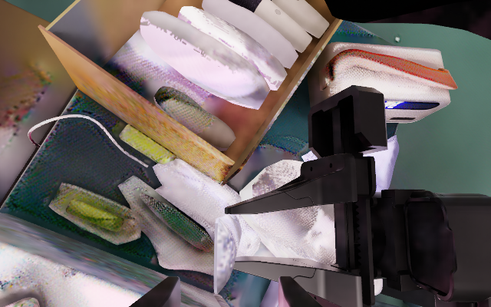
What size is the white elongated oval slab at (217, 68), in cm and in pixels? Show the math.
Real size: about 15.0 cm
Edges: (140, 22), (266, 97)
Apparent size = sqrt((266 - 140)^2 + (97 - 22)^2) = 147 px
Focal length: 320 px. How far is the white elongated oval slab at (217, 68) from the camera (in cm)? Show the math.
Depth = focal length * real size / apparent size = 320 * 15.0 / 147 = 32.7 cm
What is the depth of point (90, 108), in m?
0.368
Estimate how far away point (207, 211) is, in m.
0.354
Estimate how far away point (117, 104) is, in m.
0.326
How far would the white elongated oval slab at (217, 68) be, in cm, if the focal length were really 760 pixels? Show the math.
Depth = focal length * real size / apparent size = 760 * 15.0 / 147 = 77.6 cm
